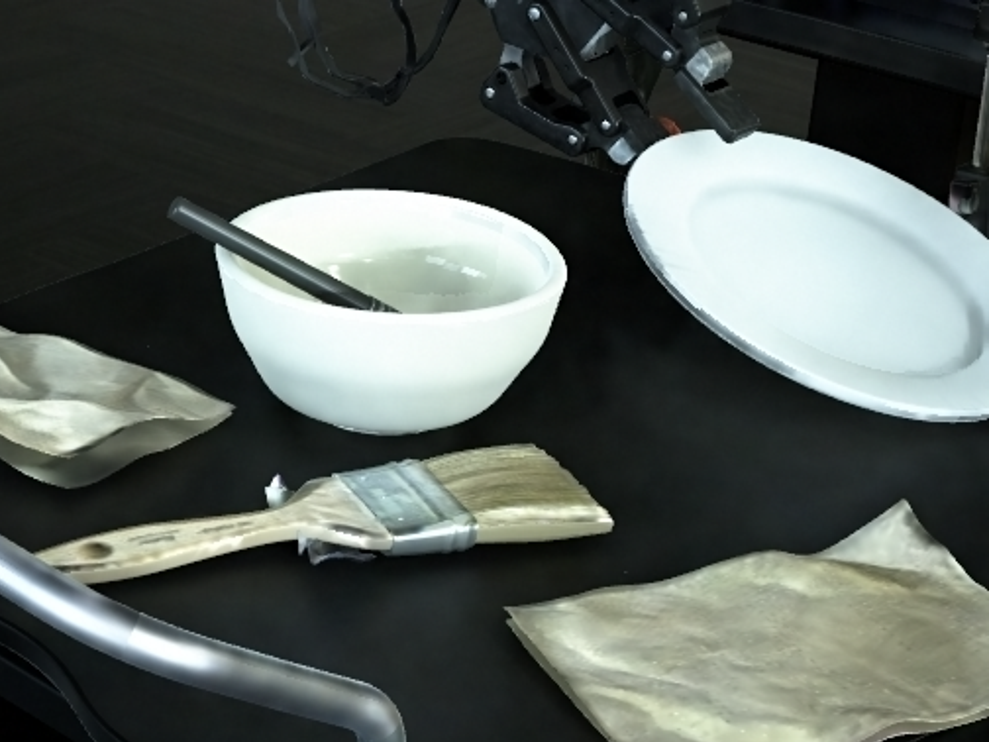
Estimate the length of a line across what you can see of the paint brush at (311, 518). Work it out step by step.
Actual size: about 19.6 cm
Endpoints: (41, 550), (582, 486)
Apparent size = sqrt((582 - 41)^2 + (550 - 486)^2) = 545 px
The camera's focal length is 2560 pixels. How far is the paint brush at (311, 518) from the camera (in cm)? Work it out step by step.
Depth = focal length * actual size / apparent size = 2560 * 19.6 / 545 = 92.1 cm
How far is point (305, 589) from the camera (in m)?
0.86
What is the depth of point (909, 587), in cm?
87.9
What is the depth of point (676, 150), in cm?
110.4
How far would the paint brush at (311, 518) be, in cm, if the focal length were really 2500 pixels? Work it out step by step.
Depth = focal length * actual size / apparent size = 2500 * 19.6 / 545 = 89.9 cm
